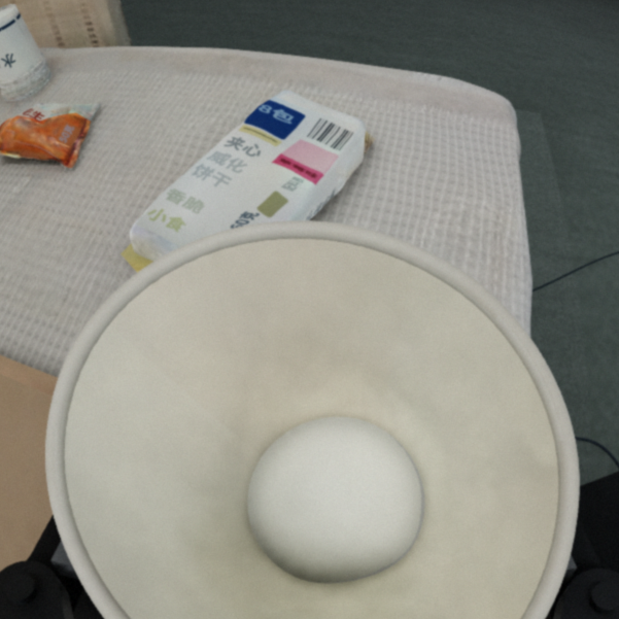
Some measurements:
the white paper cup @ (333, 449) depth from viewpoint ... 135 mm
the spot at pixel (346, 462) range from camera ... 132 mm
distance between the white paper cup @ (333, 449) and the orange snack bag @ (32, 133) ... 445 mm
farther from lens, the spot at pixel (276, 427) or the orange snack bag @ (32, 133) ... the orange snack bag @ (32, 133)
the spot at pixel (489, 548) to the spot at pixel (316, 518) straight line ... 67 mm
